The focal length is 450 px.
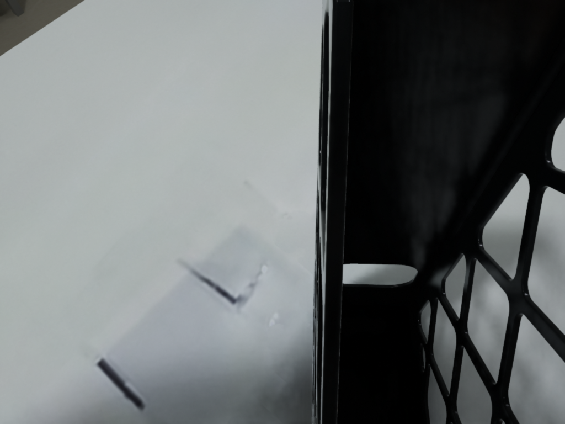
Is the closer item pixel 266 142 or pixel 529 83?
pixel 529 83

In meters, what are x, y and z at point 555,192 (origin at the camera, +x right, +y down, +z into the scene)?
(0.231, -0.017, 0.378)

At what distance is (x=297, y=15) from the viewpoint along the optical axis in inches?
20.02

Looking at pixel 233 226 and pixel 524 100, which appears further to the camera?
pixel 233 226

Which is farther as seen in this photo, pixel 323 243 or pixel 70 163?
pixel 70 163

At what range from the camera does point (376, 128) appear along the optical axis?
0.531ft

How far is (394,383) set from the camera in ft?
1.006

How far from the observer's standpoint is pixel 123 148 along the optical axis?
1.394 ft

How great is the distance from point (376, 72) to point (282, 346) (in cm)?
23.6

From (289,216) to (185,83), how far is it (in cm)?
19.3

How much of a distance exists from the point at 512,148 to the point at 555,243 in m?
0.239

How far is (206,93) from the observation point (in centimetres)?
45.5

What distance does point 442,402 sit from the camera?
30.2cm

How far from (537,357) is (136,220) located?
32.6cm

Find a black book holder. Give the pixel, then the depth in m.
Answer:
(454, 80), 0.141 m

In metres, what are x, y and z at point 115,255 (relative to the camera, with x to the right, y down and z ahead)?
(-0.138, 0.036, 0.369)

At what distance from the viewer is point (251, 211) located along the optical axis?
384 millimetres

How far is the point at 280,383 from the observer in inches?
12.35
